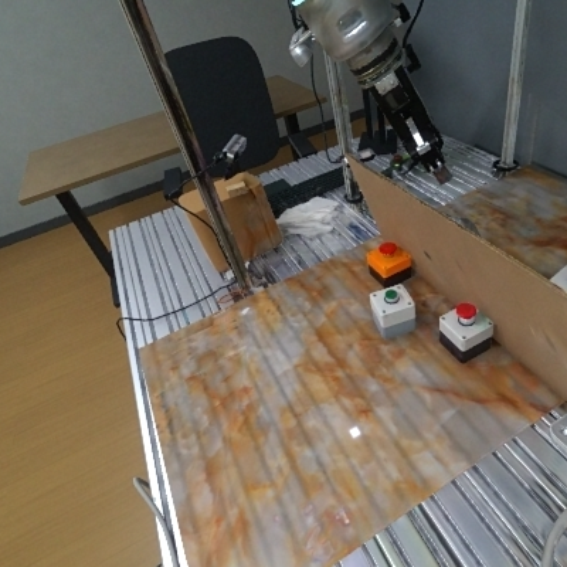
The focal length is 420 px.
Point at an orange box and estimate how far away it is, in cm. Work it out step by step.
Position in the image: (382, 260)
Edge pixels: (370, 274), (409, 254)
Size in pixels = sqrt((409 - 370)^2 + (274 - 254)^2) = 44 px
True size ≈ 10.6 cm
Distance = focal length * true size / size in pixels = 420 * 10.6 / 44 = 101.2 cm
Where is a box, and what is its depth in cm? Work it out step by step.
Position in the image: (394, 319)
Edge pixels: (386, 289), (401, 334)
Size in pixels = sqrt((401 - 386)^2 + (334 - 289)^2) = 47 px
True size ≈ 9.9 cm
Distance = focal length * true size / size in pixels = 420 * 9.9 / 47 = 88.5 cm
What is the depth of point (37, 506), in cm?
151.2
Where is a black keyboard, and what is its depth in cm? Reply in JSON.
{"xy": [308, 190], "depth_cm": 135.3}
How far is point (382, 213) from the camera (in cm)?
93.2
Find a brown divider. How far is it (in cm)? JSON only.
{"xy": [550, 311], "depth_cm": 54.1}
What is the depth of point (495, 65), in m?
1.236
